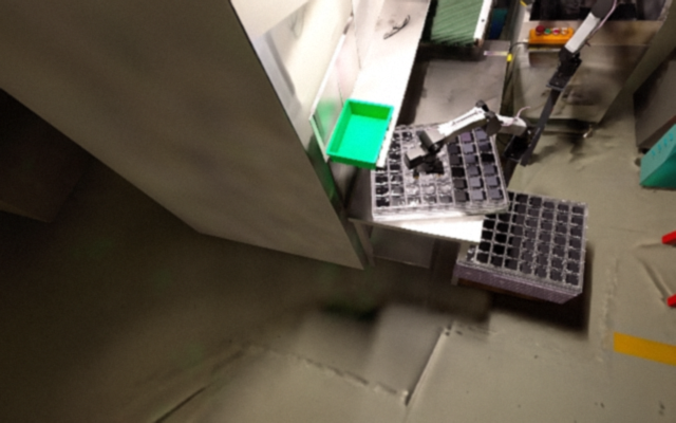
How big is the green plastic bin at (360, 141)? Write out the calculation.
True size ≈ 23.9 cm
Edges: (349, 164), (369, 102)
Size in the image = √((369 − 349)² + (164 − 102)²) = 65 px
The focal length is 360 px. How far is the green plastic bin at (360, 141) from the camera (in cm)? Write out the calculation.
Depth = focal length × true size / size in the image = 360 × 23.9 / 65 = 132.4 cm
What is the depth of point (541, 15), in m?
1.952
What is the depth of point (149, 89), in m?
1.128
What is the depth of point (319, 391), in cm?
209.5
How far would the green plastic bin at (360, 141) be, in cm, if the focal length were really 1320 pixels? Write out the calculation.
Depth = focal length × true size / size in the image = 1320 × 23.9 / 65 = 485.4 cm
